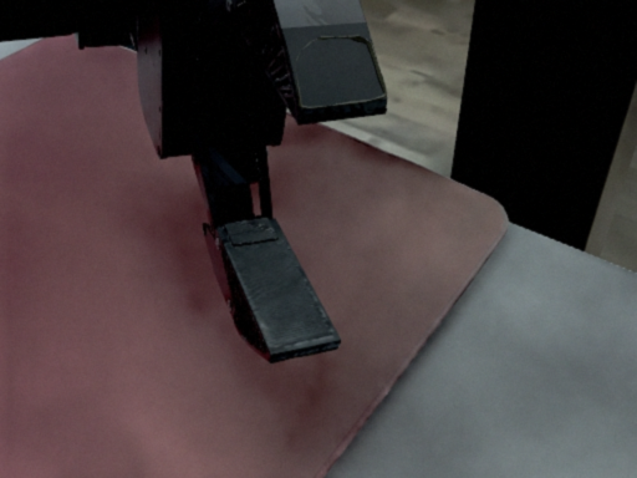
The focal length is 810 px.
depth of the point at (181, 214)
523 mm

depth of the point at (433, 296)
470 mm

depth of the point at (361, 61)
222 mm

